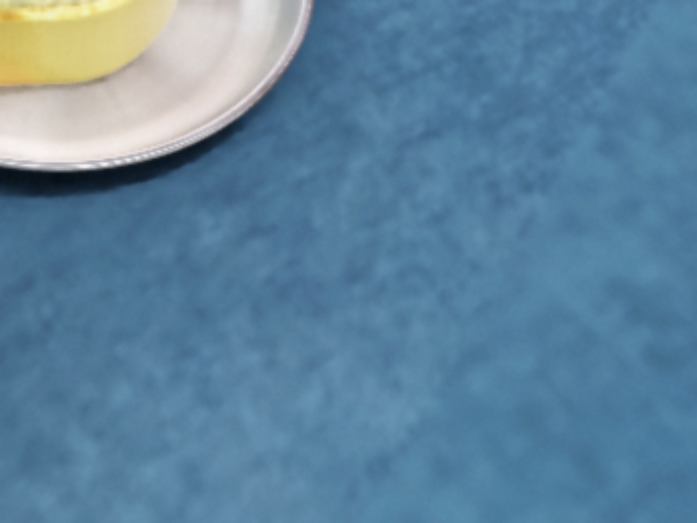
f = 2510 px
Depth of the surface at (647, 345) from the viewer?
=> 0.618 m.
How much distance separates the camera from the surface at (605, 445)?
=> 0.599 m.
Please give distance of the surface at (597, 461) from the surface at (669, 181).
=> 0.091 m.
